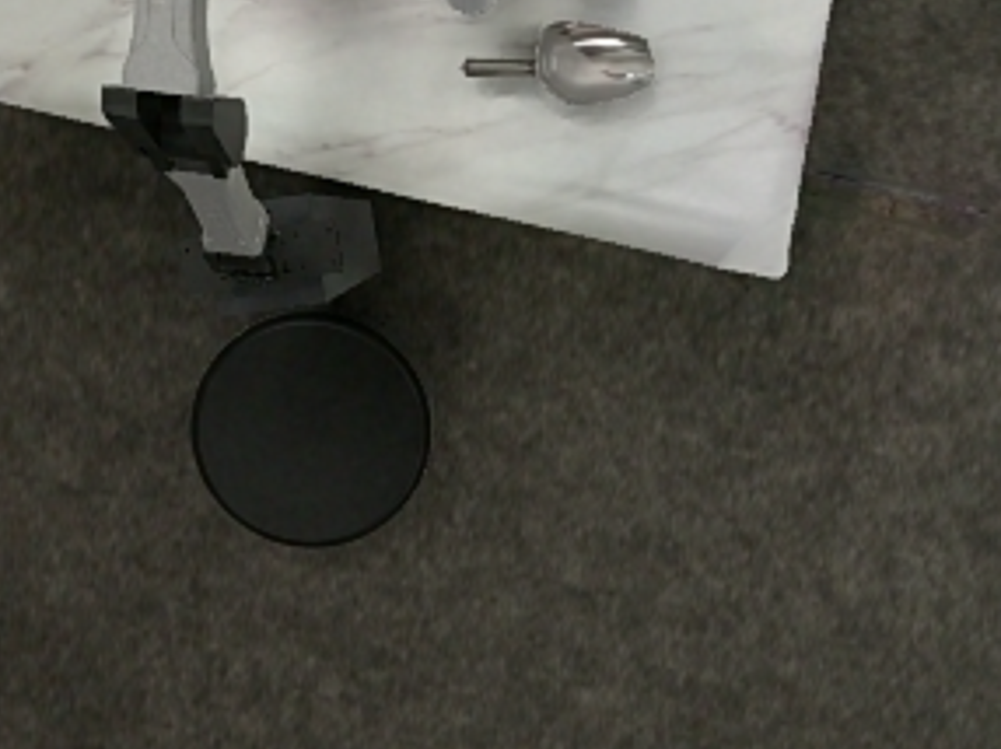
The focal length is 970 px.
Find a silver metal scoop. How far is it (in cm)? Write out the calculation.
Location: (586, 61)
Endpoints: (462, 63), (654, 63)
Apparent size = 654 - 462 = 192 px
Actual size ≈ 24.1 cm
Depth = focal length * actual size / apparent size = 970 * 24.1 / 192 = 121.8 cm
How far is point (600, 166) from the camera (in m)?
1.24
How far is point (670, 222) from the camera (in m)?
1.25
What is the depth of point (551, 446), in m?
2.02
